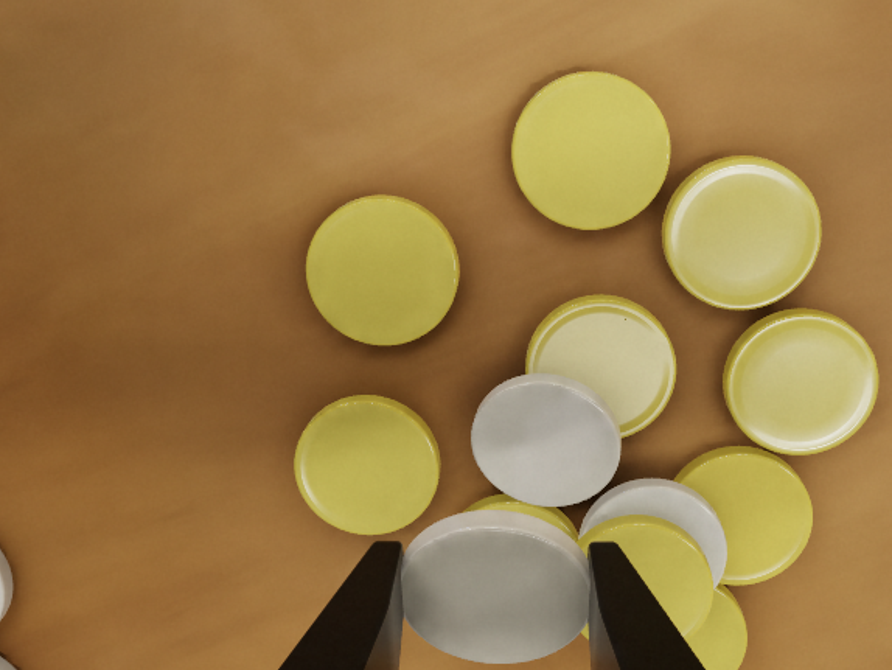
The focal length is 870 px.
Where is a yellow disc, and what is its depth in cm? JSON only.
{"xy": [811, 361], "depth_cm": 16.3}
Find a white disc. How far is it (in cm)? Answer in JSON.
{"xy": [494, 558], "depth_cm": 12.2}
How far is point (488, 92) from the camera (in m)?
0.158
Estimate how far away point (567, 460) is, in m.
0.165
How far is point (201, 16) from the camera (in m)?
0.157
